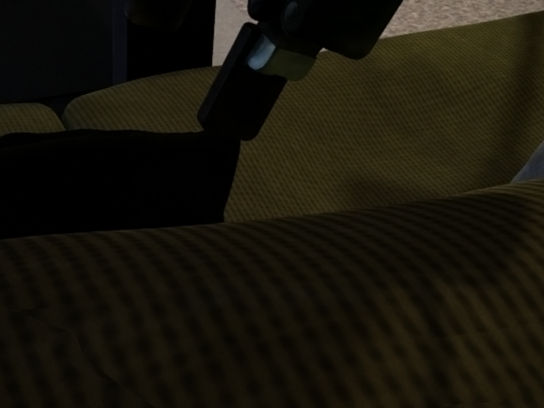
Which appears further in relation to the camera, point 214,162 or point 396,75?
point 396,75

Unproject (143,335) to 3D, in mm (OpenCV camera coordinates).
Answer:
(-28, 29, 236)

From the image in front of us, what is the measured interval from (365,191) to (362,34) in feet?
2.32

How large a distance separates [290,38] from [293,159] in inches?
27.43

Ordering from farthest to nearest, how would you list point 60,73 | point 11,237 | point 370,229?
1. point 60,73
2. point 11,237
3. point 370,229

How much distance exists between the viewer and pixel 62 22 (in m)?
1.79

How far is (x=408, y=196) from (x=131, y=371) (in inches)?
31.84

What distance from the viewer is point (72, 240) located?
0.27 m

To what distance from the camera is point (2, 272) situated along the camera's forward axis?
25.1 centimetres

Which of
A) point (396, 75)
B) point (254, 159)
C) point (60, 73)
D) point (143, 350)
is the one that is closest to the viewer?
point (143, 350)

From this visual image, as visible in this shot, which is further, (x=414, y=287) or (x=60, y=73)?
(x=60, y=73)

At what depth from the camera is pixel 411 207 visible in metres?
0.32

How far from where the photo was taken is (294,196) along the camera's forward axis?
0.98 m

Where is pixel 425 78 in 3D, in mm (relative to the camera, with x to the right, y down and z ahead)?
(162, -133, 1163)

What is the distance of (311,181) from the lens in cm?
101.2

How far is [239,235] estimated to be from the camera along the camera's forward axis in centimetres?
28.1

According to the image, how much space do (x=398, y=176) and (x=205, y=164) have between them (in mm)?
667

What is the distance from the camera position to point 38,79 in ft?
5.35

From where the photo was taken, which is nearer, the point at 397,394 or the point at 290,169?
the point at 397,394

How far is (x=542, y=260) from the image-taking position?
0.924ft

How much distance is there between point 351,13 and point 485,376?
0.12 meters

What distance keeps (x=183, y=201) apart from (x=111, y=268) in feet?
0.47

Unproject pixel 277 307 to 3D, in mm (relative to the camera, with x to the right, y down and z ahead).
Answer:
(1, 24, 246)
